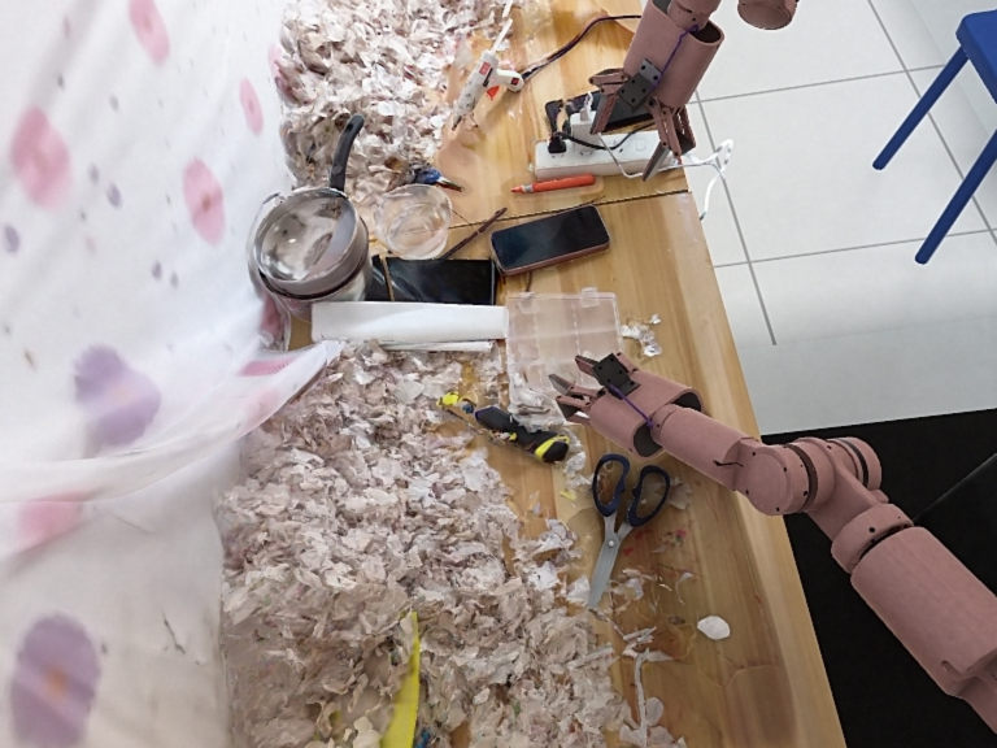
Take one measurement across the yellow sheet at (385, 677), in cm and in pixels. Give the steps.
Actual span ≈ 8.2 cm
Endpoints: (339, 677), (419, 677)
Apparent span = 419 - 339 = 80 px
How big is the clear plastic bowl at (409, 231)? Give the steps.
Actual span ≈ 10.6 cm
Endpoints: (375, 224), (448, 224)
Apparent span = 448 - 375 = 73 px
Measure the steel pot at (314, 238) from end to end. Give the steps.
Actual span ≈ 14.5 cm
Endpoints: (258, 268), (359, 218)
Apparent span = sqrt((359 - 258)^2 + (268 - 218)^2) = 113 px
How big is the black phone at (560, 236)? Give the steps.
Actual span ≈ 16.1 cm
Endpoints: (496, 256), (604, 224)
Apparent span = sqrt((604 - 496)^2 + (256 - 224)^2) = 113 px
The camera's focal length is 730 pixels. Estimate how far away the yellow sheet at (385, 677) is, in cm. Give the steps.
Depth = focal length * actual span / apparent span = 730 * 8.2 / 80 = 74.8 cm
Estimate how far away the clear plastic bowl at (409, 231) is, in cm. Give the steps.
Depth = focal length * actual span / apparent span = 730 * 10.6 / 73 = 106.0 cm
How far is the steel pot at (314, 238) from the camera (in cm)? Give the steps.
Depth = focal length * actual span / apparent span = 730 * 14.5 / 113 = 93.7 cm
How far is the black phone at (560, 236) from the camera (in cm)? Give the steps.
Depth = focal length * actual span / apparent span = 730 * 16.1 / 113 = 104.0 cm
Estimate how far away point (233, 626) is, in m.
0.74
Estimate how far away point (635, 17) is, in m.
1.23
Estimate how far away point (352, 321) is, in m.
0.96
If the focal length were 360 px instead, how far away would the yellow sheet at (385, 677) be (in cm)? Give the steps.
Depth = focal length * actual span / apparent span = 360 * 8.2 / 80 = 36.9 cm
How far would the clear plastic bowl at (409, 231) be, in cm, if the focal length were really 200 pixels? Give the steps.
Depth = focal length * actual span / apparent span = 200 * 10.6 / 73 = 29.0 cm
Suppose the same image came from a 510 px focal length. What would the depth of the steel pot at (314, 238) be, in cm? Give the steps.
Depth = focal length * actual span / apparent span = 510 * 14.5 / 113 = 65.4 cm
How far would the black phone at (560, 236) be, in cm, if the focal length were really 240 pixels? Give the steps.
Depth = focal length * actual span / apparent span = 240 * 16.1 / 113 = 34.2 cm
